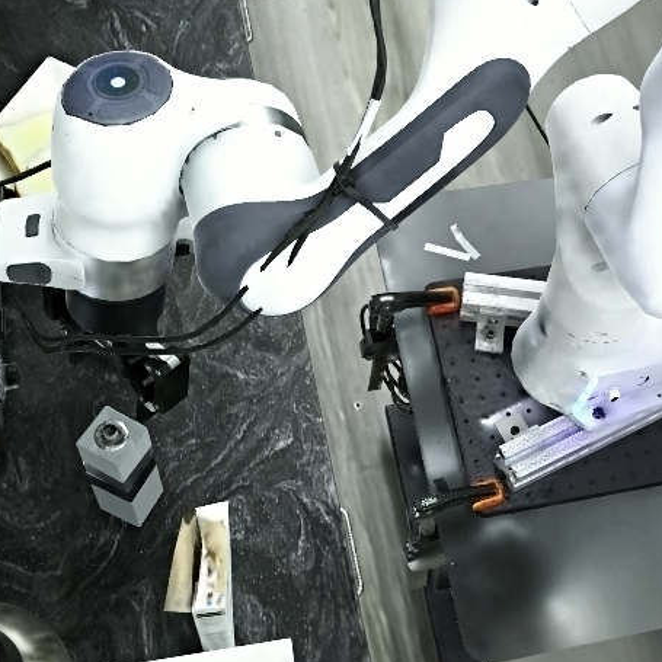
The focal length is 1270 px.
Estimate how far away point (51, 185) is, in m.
1.376
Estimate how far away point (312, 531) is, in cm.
127.7
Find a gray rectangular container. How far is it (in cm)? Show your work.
Location: (127, 463)
Edges: (88, 478), (154, 455)
Span in the image = √((154 − 88)² + (478 − 455)²) = 70 px
True span ≈ 6.3 cm
Distance = focal length × true span ÷ span in the image = 1270 × 6.3 ÷ 70 = 114.3 cm
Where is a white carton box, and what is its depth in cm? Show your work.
Location: (211, 528)
Edges: (194, 507), (200, 638)
Span in the image = √((200 − 194)² + (638 − 507)²) = 131 px
True span ≈ 11.8 cm
Distance = focal length × true span ÷ span in the image = 1270 × 11.8 ÷ 131 = 114.4 cm
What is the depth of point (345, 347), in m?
2.363
